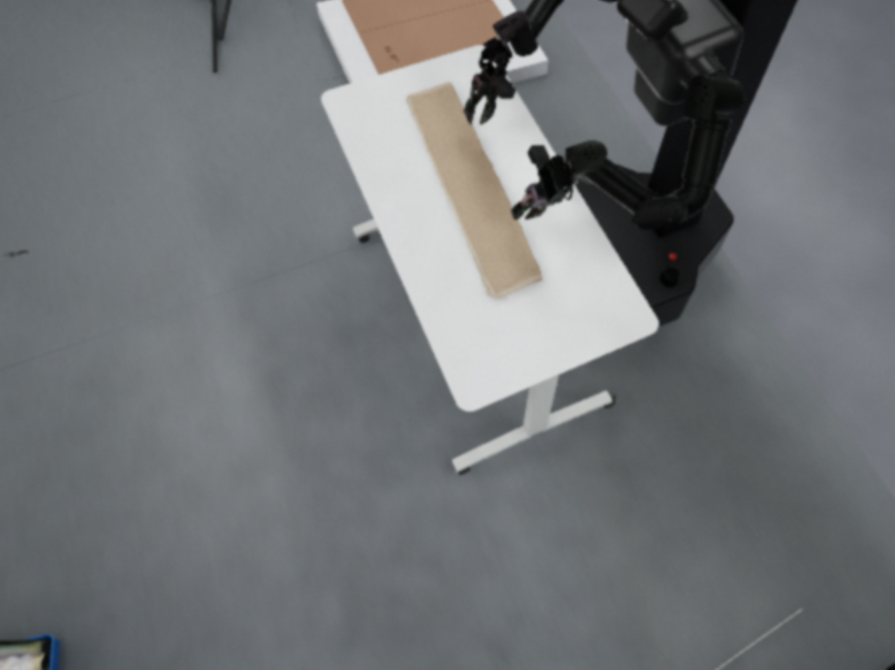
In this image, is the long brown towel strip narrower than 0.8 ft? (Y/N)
Y.
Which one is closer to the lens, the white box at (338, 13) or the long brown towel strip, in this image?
The long brown towel strip.
